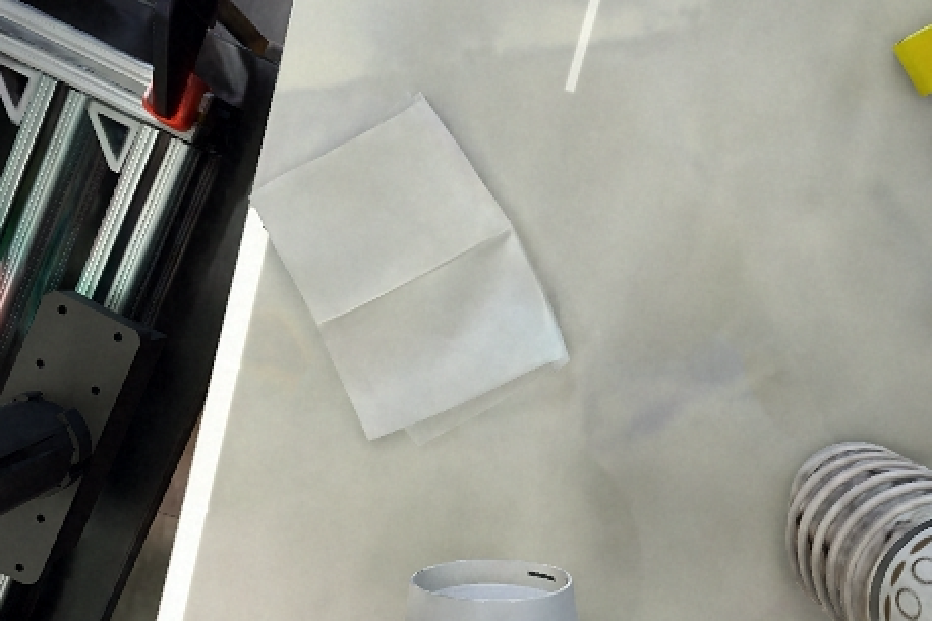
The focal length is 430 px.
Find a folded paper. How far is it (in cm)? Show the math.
Location: (377, 275)
Opposite edges: (346, 142), (481, 412)
Apparent size = sqrt((481 - 346)^2 + (412 - 142)^2) = 302 px
Physical size ≈ 16.5 cm
Depth = focal length * physical size / apparent size = 430 * 16.5 / 302 = 23.5 cm
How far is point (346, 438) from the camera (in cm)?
24.5
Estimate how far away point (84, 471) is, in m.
0.287
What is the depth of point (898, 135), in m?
0.225
